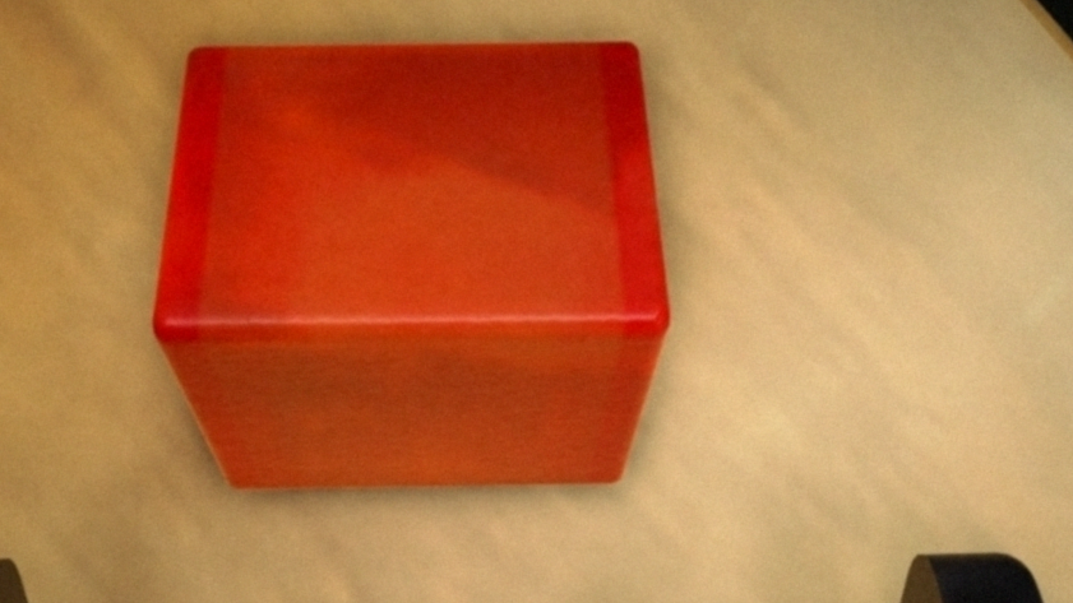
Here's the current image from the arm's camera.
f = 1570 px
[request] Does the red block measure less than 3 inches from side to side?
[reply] yes
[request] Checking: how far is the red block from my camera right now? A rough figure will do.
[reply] roughly 5 inches
